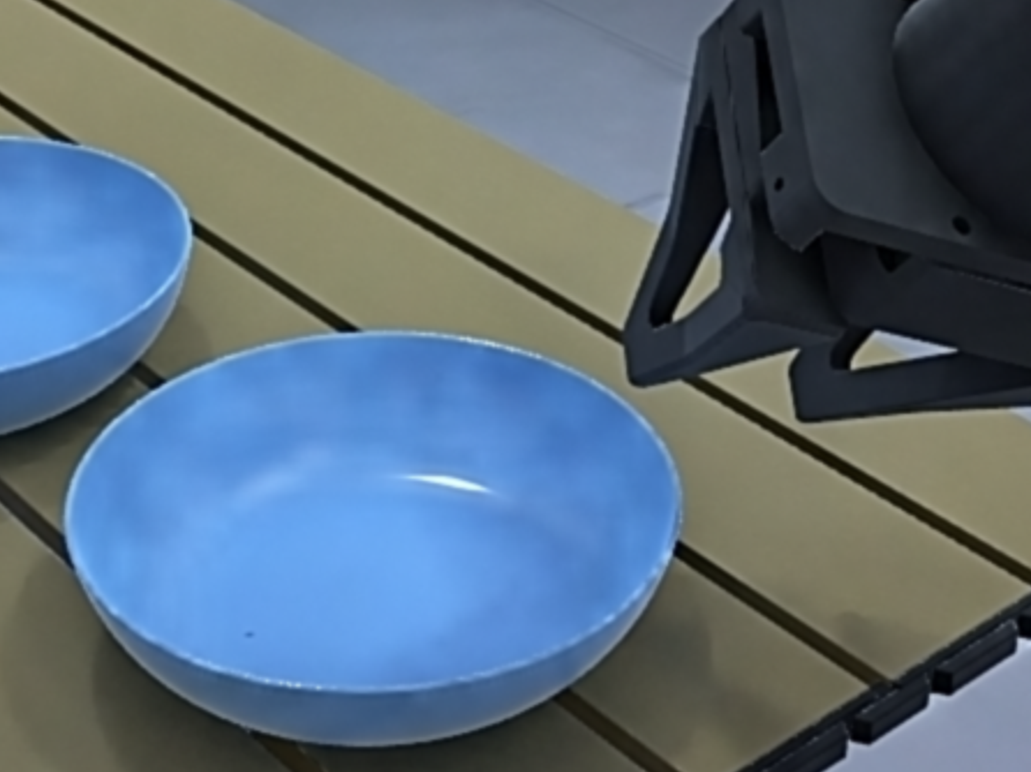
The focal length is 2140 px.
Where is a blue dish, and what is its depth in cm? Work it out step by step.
Location: (500, 516)
Opposite edges: (64, 538), (677, 538)
Size in the image = 677 - 64 = 613 px
True size ~ 13.3 cm
Distance = focal length * true size / size in the image = 2140 * 13.3 / 613 = 46.4 cm
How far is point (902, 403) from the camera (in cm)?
43.9
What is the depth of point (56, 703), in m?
0.452
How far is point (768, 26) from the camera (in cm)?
37.6
